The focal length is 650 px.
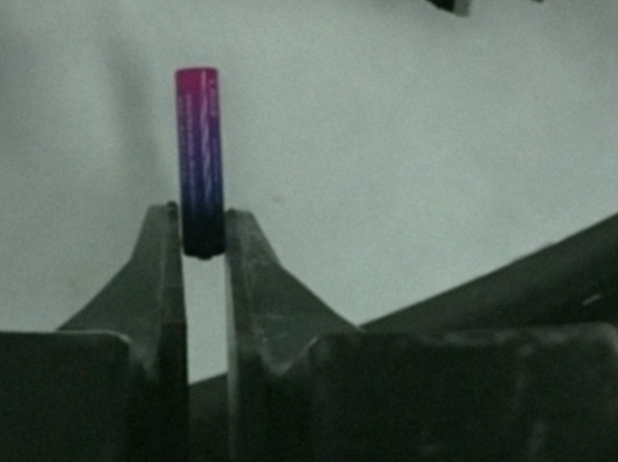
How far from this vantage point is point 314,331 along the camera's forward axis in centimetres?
8.0

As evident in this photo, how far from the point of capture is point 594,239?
9.72 inches

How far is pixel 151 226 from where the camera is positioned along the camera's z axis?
0.124m

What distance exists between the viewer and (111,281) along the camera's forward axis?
95 millimetres

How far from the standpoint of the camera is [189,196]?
14.3 centimetres

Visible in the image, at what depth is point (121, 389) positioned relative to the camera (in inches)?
1.21

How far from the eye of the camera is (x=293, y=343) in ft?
0.245
